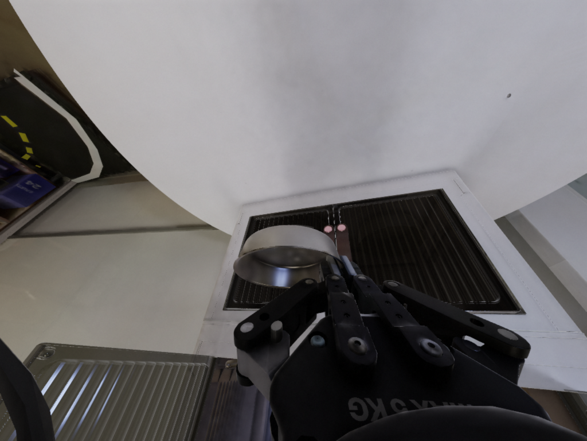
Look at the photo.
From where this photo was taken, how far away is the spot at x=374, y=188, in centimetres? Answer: Maybe 37 centimetres.
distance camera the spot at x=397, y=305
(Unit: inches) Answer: Depth: 3 inches.
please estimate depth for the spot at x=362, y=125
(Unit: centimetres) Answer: 29 centimetres, roughly.
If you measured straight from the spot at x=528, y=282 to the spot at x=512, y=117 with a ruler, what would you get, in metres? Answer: Somewhere around 0.24 metres.
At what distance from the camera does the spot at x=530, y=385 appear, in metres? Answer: Around 0.17 metres.
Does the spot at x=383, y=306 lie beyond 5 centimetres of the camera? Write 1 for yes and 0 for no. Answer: 1
